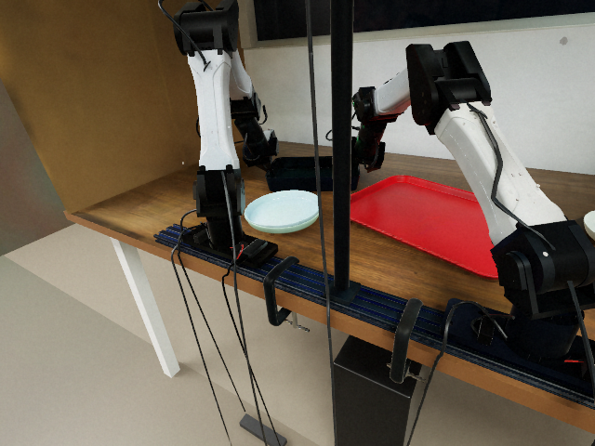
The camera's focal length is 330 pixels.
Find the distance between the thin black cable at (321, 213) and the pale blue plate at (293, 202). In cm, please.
roughly 39.7 cm
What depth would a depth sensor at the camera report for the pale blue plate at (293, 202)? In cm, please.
roughly 84.4 cm
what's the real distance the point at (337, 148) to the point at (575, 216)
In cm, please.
roughly 64.3 cm
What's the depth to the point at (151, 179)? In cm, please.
roughly 108.5 cm
